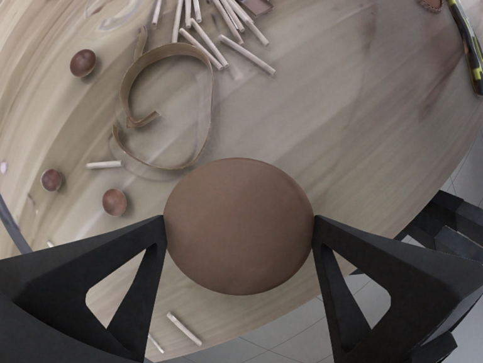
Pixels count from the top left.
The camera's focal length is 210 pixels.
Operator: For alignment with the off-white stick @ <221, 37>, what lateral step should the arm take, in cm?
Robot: 1.3 centimeters left
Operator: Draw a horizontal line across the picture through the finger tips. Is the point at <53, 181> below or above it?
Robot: above
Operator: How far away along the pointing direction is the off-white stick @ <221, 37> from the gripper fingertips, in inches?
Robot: 3.1 inches
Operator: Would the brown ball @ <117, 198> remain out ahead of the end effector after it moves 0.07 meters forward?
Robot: no
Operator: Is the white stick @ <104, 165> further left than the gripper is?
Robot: yes
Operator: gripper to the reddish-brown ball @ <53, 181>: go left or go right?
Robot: left
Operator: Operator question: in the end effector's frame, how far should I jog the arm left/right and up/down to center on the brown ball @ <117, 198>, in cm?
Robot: 9.7 centimeters left, 1.2 centimeters down
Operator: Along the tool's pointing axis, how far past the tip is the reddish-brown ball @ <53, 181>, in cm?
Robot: 5.0 centimeters
